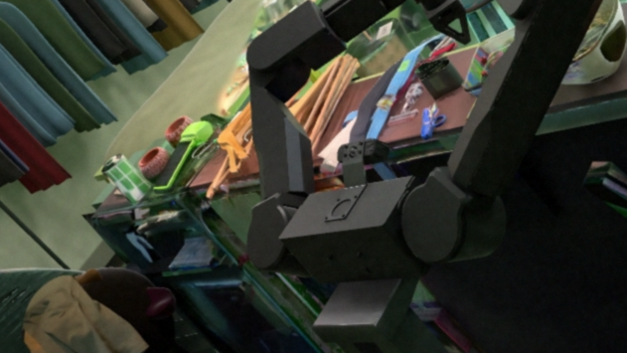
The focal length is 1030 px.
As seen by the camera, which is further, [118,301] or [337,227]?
[118,301]

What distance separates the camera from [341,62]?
8.481ft

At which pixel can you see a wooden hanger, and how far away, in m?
[295, 107], 2.509 m

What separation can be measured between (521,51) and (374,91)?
96.6cm

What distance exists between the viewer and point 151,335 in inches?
120.32

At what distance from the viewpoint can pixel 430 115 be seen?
211.5 cm

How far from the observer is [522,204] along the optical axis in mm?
2118

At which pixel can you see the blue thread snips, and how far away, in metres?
[427, 122], 2.094 metres

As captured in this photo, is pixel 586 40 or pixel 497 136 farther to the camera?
pixel 586 40

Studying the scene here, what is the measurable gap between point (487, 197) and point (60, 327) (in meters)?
1.840

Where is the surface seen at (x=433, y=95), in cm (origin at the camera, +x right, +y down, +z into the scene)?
(25.5, -17.1, 218.0)

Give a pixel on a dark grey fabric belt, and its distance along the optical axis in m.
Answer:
(362, 133), 2.254 m

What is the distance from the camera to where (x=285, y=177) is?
1.854 metres

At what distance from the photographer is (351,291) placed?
1.704m

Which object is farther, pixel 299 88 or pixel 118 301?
pixel 118 301

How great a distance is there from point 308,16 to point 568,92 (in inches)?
19.54

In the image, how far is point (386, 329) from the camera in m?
1.600

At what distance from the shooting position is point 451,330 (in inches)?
104.53

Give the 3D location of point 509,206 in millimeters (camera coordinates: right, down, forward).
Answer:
(408, 62, 2146)

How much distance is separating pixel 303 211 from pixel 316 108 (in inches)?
28.01
